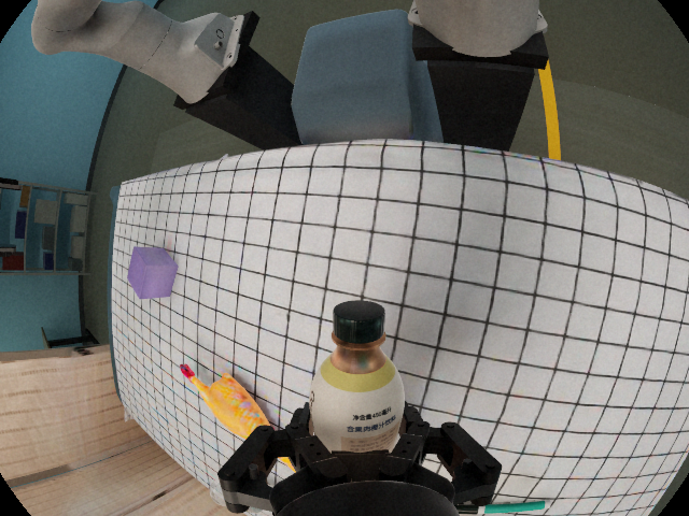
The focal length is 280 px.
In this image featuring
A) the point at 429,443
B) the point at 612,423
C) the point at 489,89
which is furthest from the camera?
the point at 489,89

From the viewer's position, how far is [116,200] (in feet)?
2.022

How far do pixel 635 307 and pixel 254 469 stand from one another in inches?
14.93

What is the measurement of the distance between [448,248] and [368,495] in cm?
25.2

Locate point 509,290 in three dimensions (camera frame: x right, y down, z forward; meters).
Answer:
(0.170, 0.034, 0.253)

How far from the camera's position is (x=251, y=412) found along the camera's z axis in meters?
0.340

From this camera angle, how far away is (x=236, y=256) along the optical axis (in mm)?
396

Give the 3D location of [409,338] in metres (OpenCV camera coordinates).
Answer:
(0.072, 0.088, 0.294)

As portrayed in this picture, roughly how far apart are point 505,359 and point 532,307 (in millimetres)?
62

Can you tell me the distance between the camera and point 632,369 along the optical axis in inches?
7.11

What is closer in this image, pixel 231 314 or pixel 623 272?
pixel 623 272

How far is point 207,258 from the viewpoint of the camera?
42.3 centimetres

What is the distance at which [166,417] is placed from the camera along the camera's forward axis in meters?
0.502

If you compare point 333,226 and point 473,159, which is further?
point 333,226

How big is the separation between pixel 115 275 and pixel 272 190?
0.605 metres

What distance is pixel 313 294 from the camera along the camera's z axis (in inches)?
13.45

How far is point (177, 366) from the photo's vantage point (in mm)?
466
